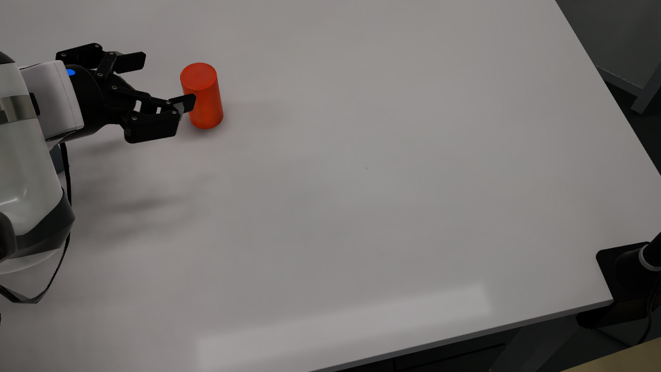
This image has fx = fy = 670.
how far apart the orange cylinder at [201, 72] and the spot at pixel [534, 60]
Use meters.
0.479 metres.
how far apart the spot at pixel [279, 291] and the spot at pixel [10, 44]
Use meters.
0.547 metres.
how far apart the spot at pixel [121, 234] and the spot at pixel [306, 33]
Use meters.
0.400 metres.
